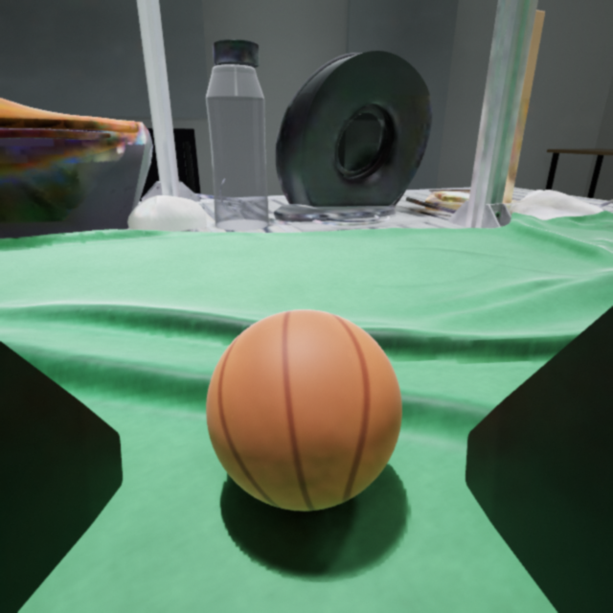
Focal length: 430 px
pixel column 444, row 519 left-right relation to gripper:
right
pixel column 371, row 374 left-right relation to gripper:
right
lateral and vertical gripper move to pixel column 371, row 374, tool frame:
right: 20 mm, then up: 11 mm
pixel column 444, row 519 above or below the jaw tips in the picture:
below
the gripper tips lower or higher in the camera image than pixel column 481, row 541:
higher
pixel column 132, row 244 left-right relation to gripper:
left
